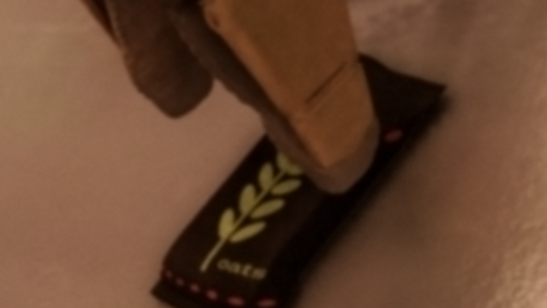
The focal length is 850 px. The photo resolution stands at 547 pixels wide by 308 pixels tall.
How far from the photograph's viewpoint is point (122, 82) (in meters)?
0.475

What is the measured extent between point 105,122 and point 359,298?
0.194m

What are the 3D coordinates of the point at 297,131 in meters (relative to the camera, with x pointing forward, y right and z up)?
(0.278, 0.008, 0.007)

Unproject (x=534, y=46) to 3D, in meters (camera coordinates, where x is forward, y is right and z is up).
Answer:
(0.368, 0.115, 0.047)

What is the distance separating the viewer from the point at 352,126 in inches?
11.44

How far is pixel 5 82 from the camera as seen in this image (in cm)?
52.1

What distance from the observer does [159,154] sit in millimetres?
426

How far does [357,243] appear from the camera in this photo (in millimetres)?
342

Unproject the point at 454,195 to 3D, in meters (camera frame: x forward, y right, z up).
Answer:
(0.337, 0.073, -0.017)

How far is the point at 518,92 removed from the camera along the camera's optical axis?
0.356m

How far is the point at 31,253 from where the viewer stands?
0.420 m

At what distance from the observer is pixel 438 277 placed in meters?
0.317

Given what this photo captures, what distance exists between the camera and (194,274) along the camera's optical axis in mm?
346
